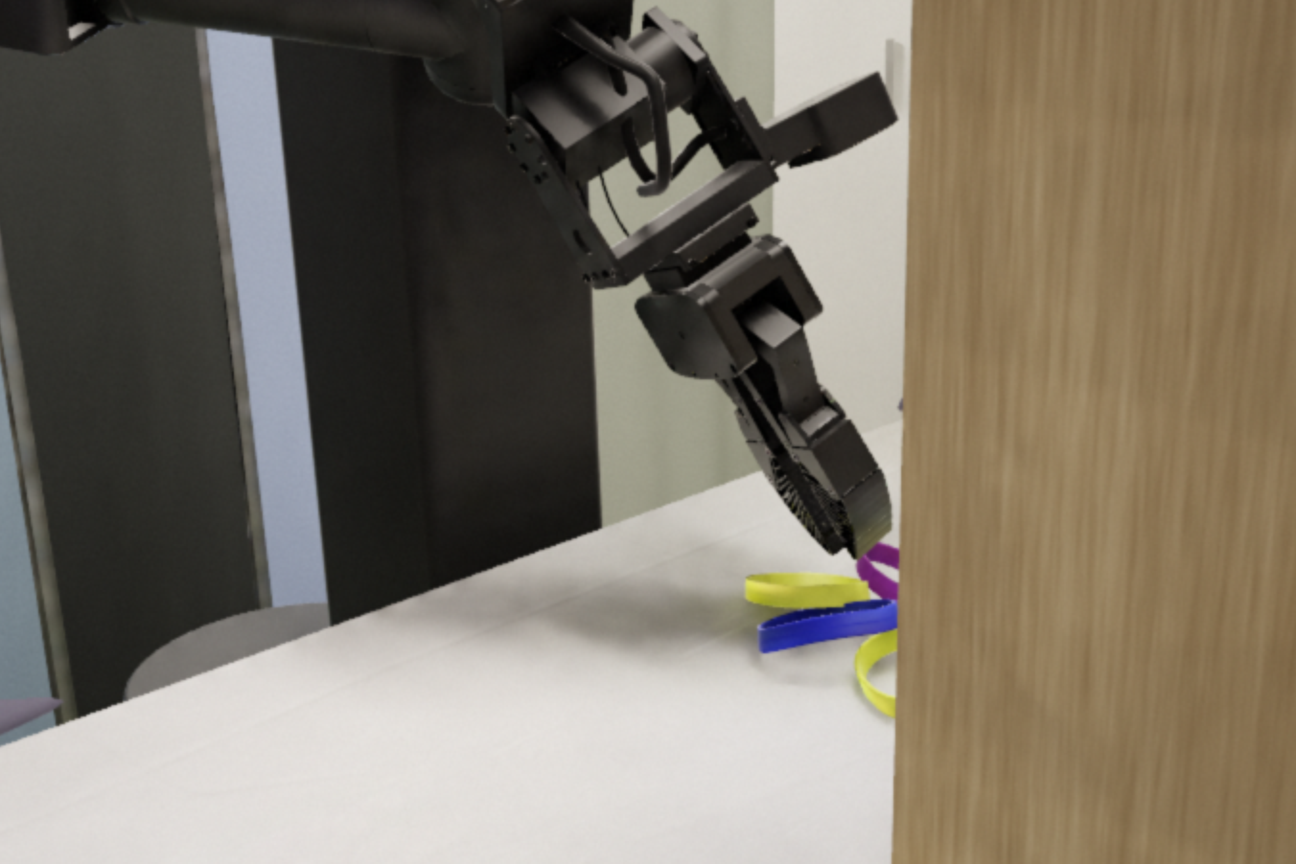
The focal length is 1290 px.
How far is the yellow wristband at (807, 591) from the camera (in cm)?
68.2
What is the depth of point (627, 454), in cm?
227.0
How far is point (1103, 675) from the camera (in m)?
0.355
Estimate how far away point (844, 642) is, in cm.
66.6
